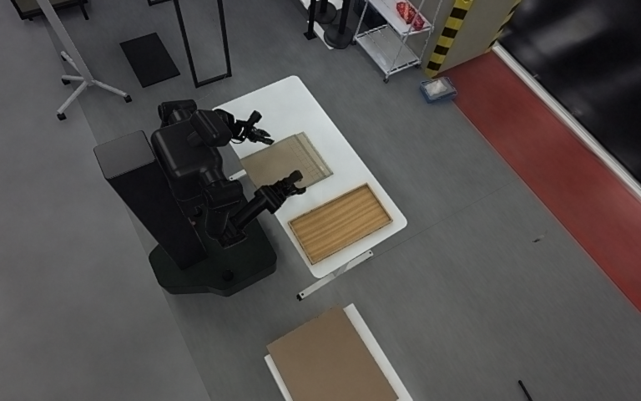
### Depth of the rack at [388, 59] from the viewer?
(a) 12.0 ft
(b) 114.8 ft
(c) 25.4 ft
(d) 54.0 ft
(a) 12.0 ft

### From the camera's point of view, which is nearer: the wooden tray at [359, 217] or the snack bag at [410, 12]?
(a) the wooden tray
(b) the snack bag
(a) the wooden tray

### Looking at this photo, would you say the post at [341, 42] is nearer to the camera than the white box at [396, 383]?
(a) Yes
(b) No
(b) No

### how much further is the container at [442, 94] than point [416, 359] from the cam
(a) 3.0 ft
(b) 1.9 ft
(a) 3.0 ft

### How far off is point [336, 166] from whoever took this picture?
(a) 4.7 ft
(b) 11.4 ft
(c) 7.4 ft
(c) 7.4 ft

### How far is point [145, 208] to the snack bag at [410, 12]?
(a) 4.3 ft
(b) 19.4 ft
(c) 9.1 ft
(c) 9.1 ft

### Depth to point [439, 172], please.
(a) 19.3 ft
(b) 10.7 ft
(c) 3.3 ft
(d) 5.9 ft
(b) 10.7 ft

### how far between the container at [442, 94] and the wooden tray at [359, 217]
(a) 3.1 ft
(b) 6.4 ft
(b) 6.4 ft

